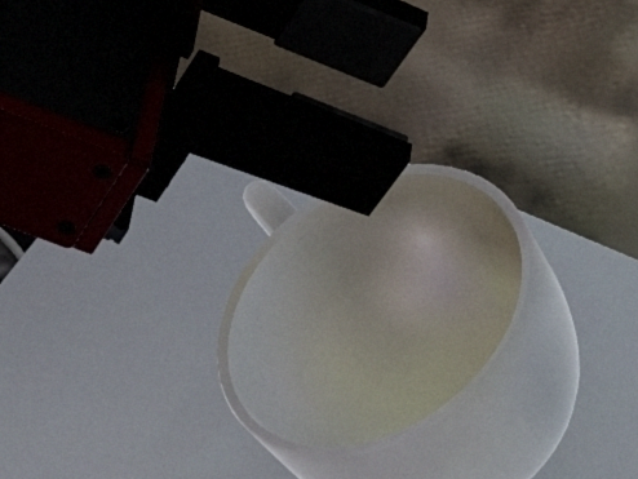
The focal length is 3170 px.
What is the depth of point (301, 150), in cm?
89.5
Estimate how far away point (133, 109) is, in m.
0.849
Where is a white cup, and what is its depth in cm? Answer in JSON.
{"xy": [457, 344], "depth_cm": 98.4}
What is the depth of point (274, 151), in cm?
89.6
